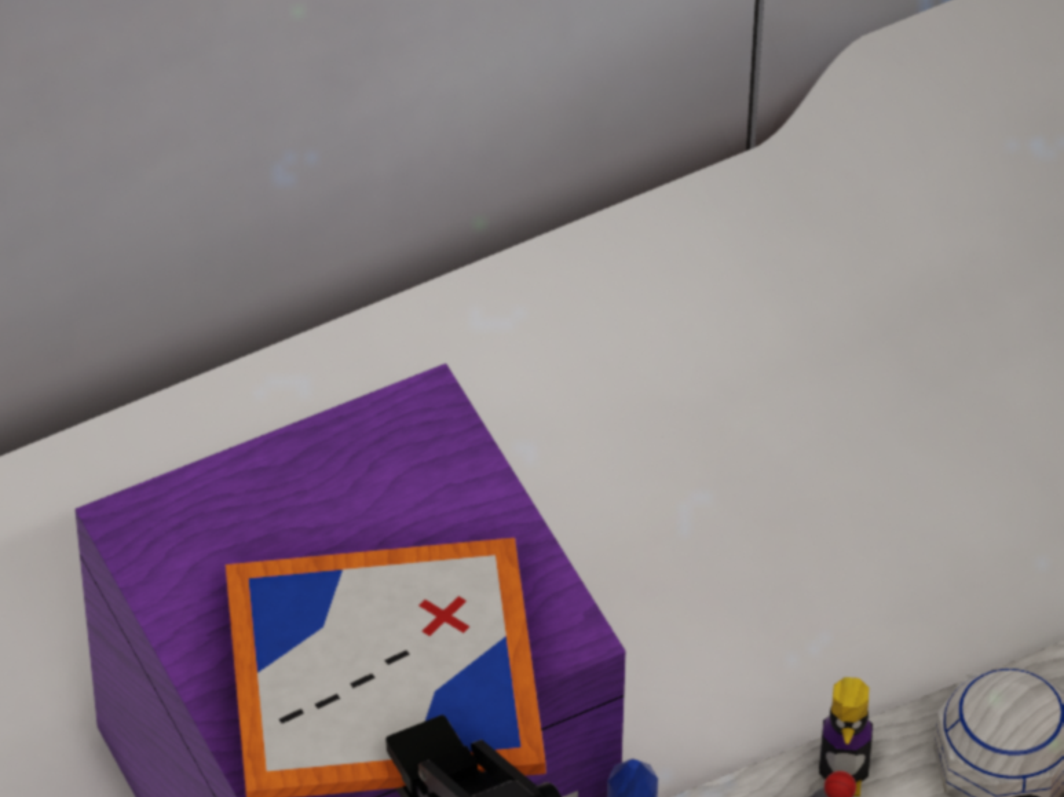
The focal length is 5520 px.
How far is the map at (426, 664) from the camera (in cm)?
148.7
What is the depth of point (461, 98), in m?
1.720
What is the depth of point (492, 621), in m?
1.498
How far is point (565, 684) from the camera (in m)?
1.511
